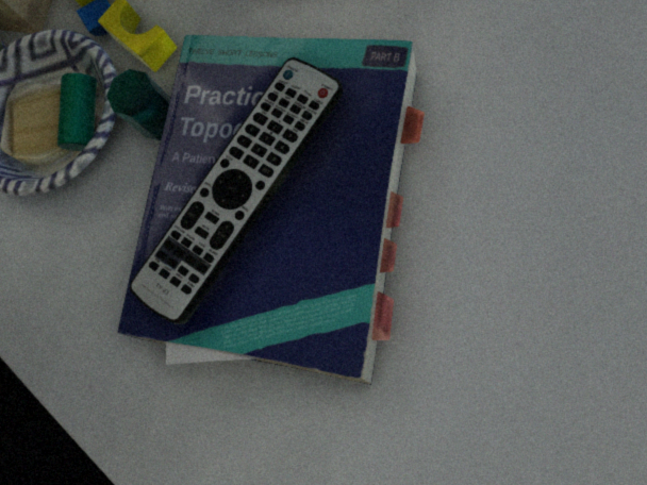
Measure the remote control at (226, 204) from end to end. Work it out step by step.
Physical size ≈ 20.6 cm
Endpoints: (152, 311), (320, 69)
Apparent size = √((320 - 152)² + (311 - 69)²) = 295 px
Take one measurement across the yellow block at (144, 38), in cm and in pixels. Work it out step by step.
Physical size ≈ 6.7 cm
Endpoints: (107, 8), (168, 58)
Apparent size = √((168 - 107)² + (58 - 8)²) = 79 px
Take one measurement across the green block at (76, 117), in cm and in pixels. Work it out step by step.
Physical size ≈ 6.5 cm
Endpoints: (74, 150), (79, 73)
Apparent size = √((79 - 74)² + (150 - 73)²) = 77 px
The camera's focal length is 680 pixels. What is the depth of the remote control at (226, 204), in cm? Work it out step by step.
Distance from the camera = focal length · physical size / apparent size = 680 · 20.6 / 295 = 47.5 cm
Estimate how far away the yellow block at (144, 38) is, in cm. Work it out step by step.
Distance from the camera = focal length · physical size / apparent size = 680 · 6.7 / 79 = 57.7 cm
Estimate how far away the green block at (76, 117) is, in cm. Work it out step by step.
Distance from the camera = focal length · physical size / apparent size = 680 · 6.5 / 77 = 57.4 cm
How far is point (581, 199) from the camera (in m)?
0.469
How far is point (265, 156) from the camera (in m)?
0.471
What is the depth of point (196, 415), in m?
0.508
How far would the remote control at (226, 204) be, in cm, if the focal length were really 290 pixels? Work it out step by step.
Distance from the camera = focal length · physical size / apparent size = 290 · 20.6 / 295 = 20.3 cm
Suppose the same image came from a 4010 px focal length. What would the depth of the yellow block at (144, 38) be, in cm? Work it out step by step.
Distance from the camera = focal length · physical size / apparent size = 4010 · 6.7 / 79 = 340.1 cm
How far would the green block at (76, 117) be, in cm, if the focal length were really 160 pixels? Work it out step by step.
Distance from the camera = focal length · physical size / apparent size = 160 · 6.5 / 77 = 13.5 cm
